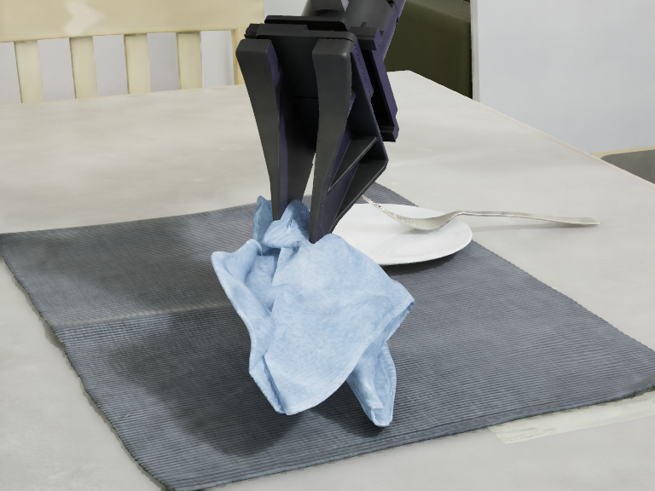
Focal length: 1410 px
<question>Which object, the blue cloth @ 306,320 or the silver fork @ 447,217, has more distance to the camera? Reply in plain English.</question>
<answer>Comparing the blue cloth @ 306,320 with the silver fork @ 447,217, the object at greater depth is the silver fork.</answer>
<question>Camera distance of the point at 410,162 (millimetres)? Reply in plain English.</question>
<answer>Relative to the camera, the point at 410,162 sits at a depth of 1262 mm.</answer>
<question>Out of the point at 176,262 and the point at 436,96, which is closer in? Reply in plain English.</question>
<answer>For the point at 176,262 versus the point at 436,96, closer to the camera is the point at 176,262.</answer>
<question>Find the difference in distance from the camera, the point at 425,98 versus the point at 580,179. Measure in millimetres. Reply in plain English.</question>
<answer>Relative to the camera, the point at 425,98 is deeper than the point at 580,179 by 289 mm.</answer>
